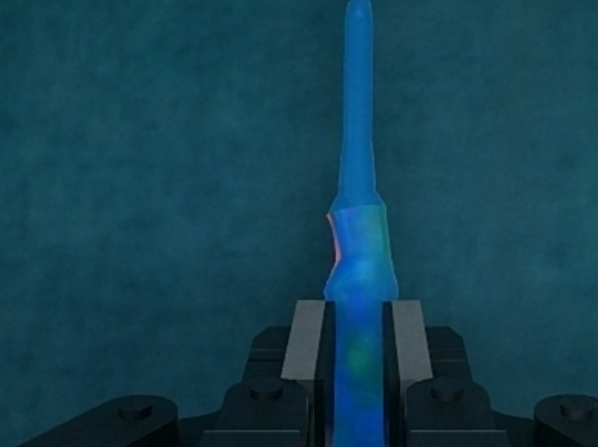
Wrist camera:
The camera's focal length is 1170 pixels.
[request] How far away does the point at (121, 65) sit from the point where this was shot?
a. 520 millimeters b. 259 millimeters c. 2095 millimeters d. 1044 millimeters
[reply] b. 259 millimeters
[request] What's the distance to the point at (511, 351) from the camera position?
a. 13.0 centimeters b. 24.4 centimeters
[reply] b. 24.4 centimeters
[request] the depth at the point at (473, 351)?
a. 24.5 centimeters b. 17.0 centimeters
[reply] a. 24.5 centimeters
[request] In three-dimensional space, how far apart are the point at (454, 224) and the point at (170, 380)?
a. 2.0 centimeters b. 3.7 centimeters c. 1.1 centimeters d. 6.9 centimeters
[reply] d. 6.9 centimeters
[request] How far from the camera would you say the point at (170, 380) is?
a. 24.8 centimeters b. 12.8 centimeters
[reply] a. 24.8 centimeters
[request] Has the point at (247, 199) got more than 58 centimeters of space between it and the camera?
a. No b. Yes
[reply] a. No
